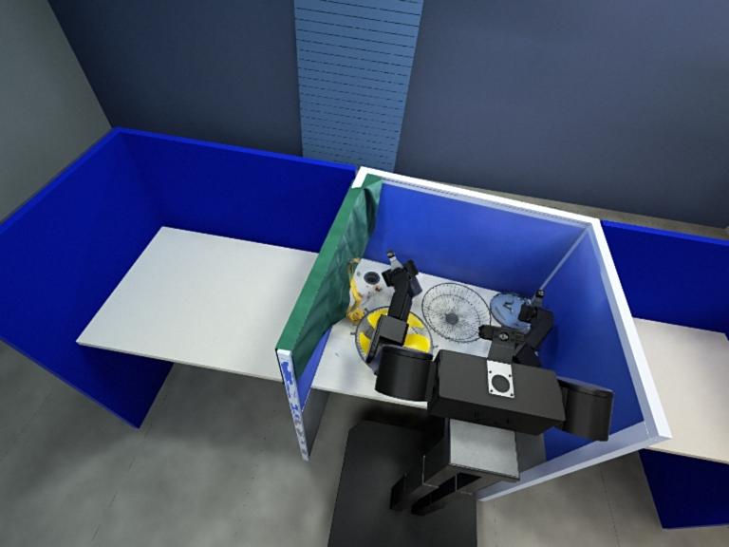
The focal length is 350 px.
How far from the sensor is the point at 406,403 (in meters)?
1.29

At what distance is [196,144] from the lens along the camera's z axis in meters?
1.36

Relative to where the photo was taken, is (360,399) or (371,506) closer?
(371,506)

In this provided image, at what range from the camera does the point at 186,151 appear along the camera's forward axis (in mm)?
1388

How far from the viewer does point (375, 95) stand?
282.8 cm

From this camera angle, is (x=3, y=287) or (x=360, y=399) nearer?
(x=3, y=287)

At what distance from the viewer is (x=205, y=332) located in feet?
4.58

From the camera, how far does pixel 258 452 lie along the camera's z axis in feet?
5.93

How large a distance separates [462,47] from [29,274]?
277.0 centimetres

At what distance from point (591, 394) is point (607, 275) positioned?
52.6cm

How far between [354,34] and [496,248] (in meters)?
2.03

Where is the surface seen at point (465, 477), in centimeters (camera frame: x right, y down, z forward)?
(26.9, 54.1, 93.4)

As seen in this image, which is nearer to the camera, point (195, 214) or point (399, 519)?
point (399, 519)

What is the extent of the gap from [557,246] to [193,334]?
1.47 metres

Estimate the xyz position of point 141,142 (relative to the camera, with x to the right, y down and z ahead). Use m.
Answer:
(-0.880, -0.516, 1.389)

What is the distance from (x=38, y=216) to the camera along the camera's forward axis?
3.619 ft

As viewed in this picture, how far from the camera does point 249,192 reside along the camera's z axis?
1.50m
